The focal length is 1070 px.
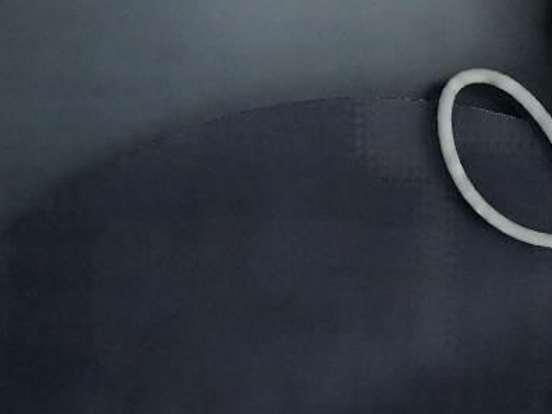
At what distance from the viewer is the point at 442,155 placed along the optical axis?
0.483ft

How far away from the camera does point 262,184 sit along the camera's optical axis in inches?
5.83

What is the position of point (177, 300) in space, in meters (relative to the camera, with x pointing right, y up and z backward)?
(-0.014, -0.013, -0.151)

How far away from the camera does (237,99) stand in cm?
14.8

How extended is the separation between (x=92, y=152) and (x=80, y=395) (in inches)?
1.38

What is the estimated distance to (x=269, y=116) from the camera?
14.7 cm

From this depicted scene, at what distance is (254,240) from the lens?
0.490 ft

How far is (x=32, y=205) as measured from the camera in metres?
0.151

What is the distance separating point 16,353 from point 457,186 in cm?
6.7

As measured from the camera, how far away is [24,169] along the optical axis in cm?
15.0

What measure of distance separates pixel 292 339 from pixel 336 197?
21mm

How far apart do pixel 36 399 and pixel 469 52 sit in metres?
0.079

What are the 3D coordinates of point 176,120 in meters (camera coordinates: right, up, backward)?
(-0.014, 0.012, -0.149)

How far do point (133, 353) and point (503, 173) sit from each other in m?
0.058

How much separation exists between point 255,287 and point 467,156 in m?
0.035

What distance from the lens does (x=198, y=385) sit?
15.3 centimetres

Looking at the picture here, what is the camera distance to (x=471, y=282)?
0.150 metres

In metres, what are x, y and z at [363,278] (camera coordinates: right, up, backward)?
(0.012, -0.010, -0.150)
